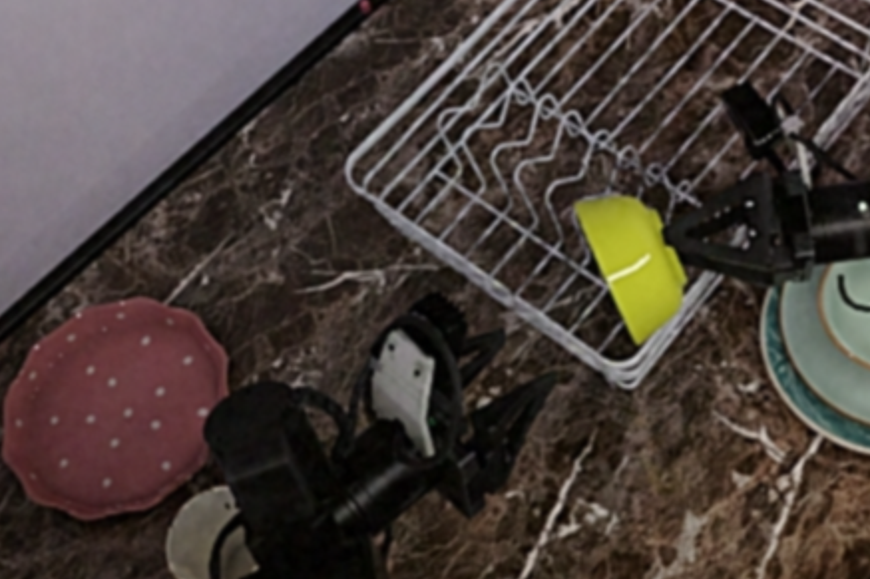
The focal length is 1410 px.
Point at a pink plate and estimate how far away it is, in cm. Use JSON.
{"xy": [154, 386], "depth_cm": 121.1}
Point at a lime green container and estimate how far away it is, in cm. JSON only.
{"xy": [634, 235], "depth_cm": 97.8}
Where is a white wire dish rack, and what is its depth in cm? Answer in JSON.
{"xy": [600, 363], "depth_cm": 110.9}
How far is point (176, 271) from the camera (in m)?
1.274
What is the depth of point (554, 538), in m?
1.130
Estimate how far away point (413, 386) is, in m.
0.833
